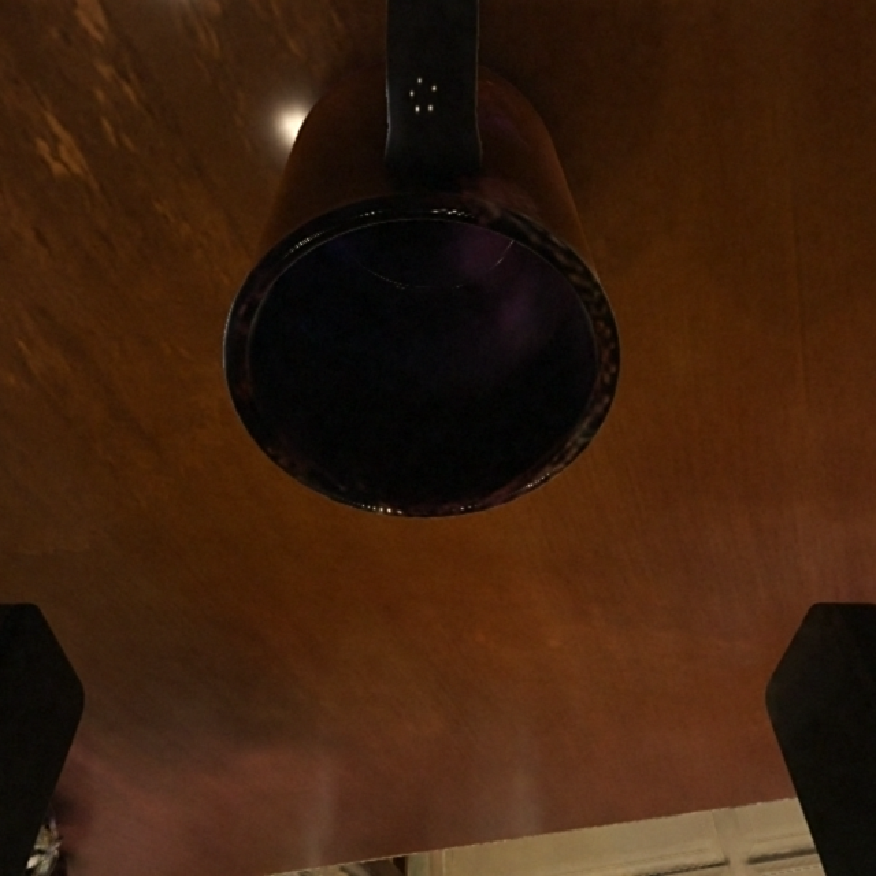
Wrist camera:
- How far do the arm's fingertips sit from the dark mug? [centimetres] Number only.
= 16.3
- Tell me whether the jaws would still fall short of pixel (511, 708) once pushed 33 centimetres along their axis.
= no
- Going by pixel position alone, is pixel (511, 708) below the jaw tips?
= yes
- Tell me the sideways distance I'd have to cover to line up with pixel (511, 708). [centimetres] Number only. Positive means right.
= 4.8
